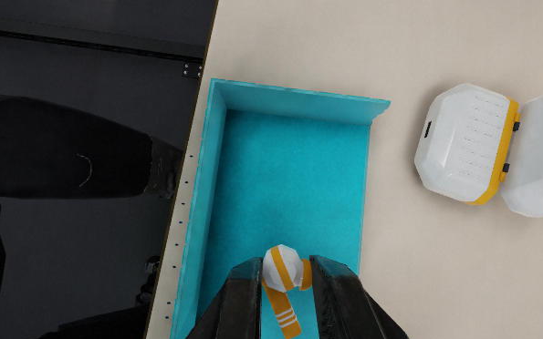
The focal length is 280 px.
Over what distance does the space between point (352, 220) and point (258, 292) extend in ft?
0.27

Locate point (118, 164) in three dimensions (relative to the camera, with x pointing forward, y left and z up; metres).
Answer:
(0.305, 0.167, 0.006)

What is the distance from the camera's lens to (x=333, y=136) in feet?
0.46

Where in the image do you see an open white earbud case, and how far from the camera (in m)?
(445, 161), 0.120 m

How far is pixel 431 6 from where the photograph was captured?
0.499 feet

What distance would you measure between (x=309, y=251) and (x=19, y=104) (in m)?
0.27

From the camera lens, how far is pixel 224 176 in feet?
0.45

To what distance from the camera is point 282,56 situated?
0.485 feet

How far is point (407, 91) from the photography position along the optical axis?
0.15 metres

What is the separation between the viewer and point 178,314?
0.10 m

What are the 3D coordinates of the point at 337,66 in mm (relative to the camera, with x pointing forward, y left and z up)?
(147, -35, 55)

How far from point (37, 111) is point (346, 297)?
29.9 cm

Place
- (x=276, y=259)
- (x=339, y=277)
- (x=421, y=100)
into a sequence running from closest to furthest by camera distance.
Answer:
(x=339, y=277), (x=276, y=259), (x=421, y=100)

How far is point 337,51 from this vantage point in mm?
148

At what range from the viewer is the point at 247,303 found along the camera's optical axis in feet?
0.20

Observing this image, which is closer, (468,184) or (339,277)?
(339,277)

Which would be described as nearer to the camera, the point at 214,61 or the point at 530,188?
the point at 530,188

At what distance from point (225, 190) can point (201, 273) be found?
1.57 inches
